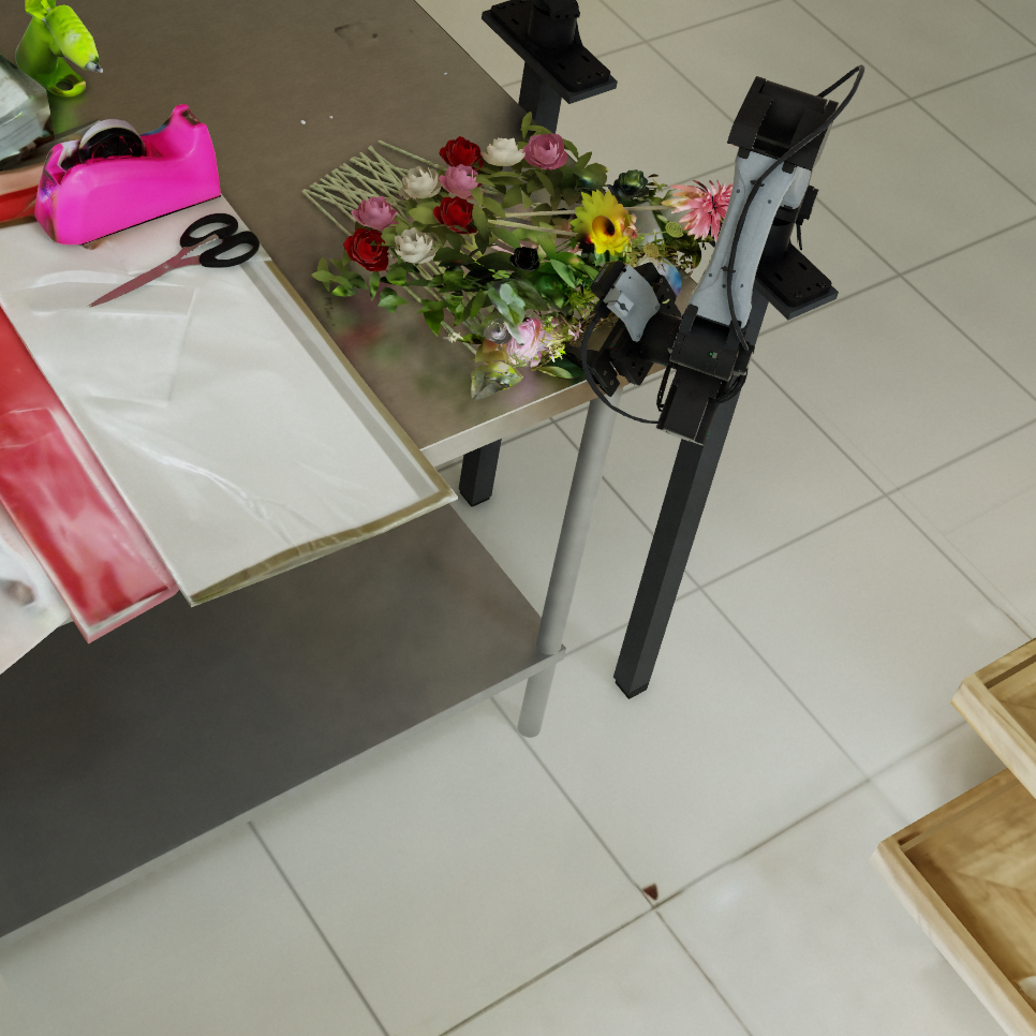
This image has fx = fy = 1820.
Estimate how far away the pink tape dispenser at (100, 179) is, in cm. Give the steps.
Physical size ≈ 21.4 cm
Endpoints: (35, 202), (211, 141)
Size in pixels = sqrt((211 - 35)^2 + (202 - 141)^2) = 186 px
Depth = focal length * physical size / size in pixels = 1820 * 21.4 / 186 = 209.4 cm
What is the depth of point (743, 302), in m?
1.881
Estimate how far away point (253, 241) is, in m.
2.142
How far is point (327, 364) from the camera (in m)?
2.038
